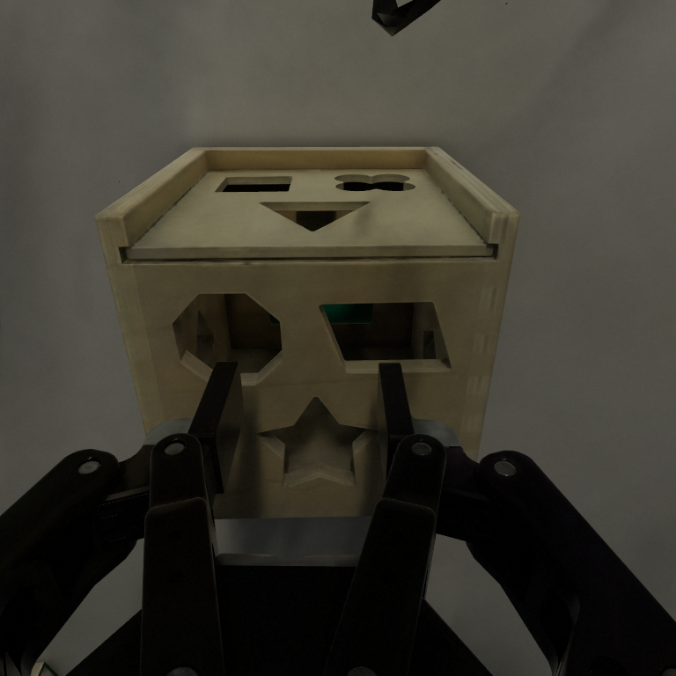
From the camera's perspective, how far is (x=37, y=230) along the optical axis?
0.310 meters

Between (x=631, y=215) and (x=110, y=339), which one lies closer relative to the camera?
(x=631, y=215)

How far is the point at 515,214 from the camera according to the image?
6.65 inches

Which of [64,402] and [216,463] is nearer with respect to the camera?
[216,463]

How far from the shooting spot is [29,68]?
0.879 ft

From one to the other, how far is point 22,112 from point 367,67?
189mm

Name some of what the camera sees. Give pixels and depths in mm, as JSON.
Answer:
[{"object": "shape sorter sliding lid", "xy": [264, 231], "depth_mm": 189}]

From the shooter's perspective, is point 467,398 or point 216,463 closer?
point 216,463

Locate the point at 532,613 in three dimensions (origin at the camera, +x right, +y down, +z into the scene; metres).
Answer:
(0.041, 0.058, 0.107)

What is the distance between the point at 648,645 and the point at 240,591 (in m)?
0.068

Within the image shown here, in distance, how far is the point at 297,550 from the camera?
0.454 meters

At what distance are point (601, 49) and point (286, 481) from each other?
0.898 feet

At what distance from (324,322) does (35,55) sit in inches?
8.73

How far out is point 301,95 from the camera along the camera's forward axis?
27.7 cm

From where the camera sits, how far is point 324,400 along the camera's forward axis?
0.204m

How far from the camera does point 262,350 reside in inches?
13.36

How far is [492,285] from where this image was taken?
181 mm

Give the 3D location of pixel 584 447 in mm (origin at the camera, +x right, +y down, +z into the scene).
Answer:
(194, 87, 403)
